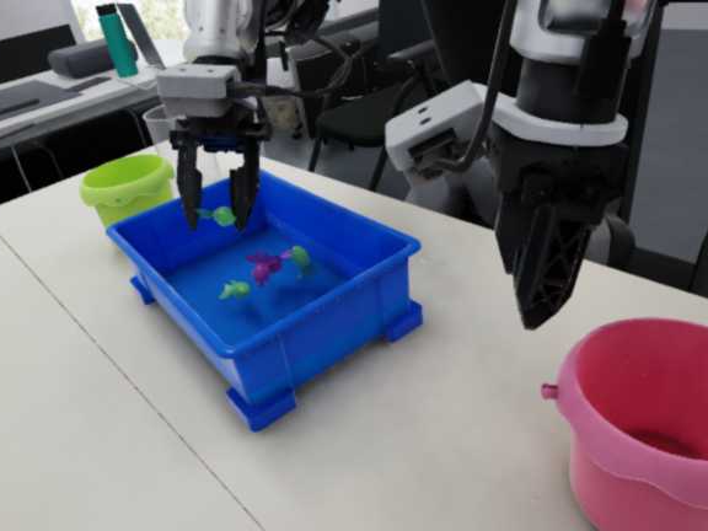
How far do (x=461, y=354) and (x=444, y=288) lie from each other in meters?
0.098

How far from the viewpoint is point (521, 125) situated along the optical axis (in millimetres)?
266

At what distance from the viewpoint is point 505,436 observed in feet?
1.297

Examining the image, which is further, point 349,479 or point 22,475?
point 22,475

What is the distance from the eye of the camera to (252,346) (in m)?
0.384

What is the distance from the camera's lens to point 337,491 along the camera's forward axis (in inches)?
14.76

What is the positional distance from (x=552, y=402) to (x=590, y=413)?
0.447 ft

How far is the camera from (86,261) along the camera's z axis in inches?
27.59

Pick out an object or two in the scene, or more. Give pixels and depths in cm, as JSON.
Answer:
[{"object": "green toy fish", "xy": [298, 257], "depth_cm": 55.1}]

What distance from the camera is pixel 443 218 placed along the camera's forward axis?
672 millimetres

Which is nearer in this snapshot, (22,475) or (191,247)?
(22,475)

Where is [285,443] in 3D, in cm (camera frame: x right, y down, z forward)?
(-5.2, 13.6, 41.5)

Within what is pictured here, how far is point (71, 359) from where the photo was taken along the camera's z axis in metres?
0.533

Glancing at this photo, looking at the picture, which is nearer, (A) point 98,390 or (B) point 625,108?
(A) point 98,390

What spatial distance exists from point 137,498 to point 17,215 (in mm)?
658

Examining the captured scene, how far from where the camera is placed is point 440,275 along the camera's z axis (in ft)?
1.874

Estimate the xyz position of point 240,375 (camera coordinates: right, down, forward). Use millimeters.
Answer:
(-85, 82, 406)

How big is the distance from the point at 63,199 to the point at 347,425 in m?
0.711
